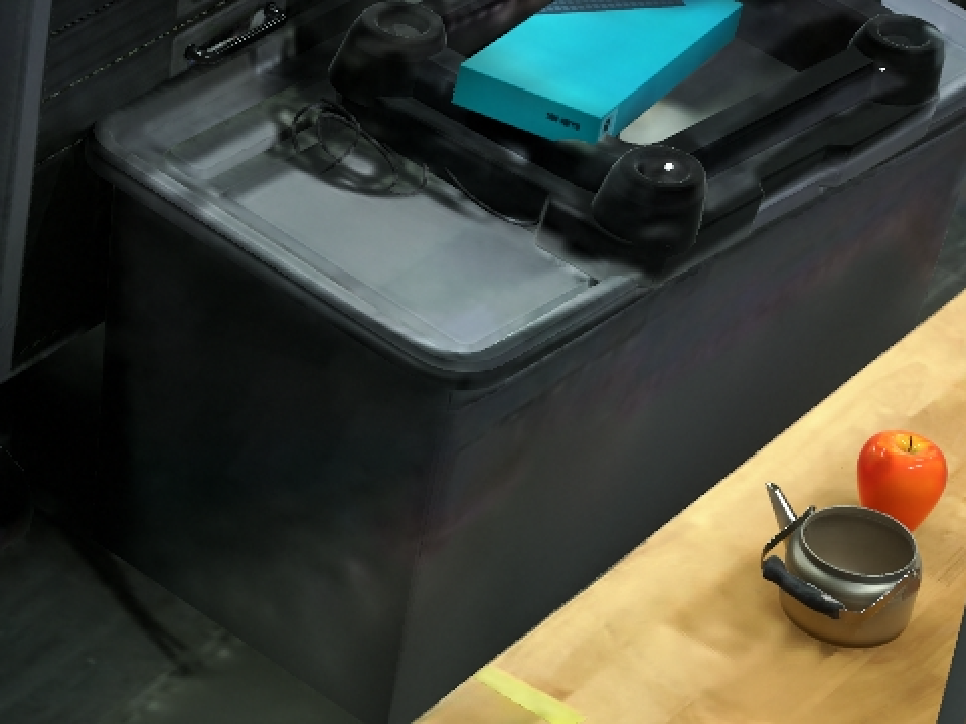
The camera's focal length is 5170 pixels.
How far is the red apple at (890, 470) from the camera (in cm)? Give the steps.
Actual size ≈ 7.6 cm
Edges: (859, 453), (939, 496)
Size in the image = √((939 − 859)² + (496 − 453)²) = 91 px
Distance = focal length × actual size ÷ size in the image = 5170 × 7.6 ÷ 91 = 431.8 cm
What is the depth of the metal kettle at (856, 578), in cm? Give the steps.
Actual size ≈ 13.2 cm
Edges: (761, 553), (917, 594)
Size in the image = √((917 − 761)² + (594 − 553)²) = 161 px
Distance = focal length × actual size ÷ size in the image = 5170 × 13.2 ÷ 161 = 423.9 cm
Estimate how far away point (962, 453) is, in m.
4.503
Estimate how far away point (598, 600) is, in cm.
424.1
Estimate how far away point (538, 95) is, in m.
5.193
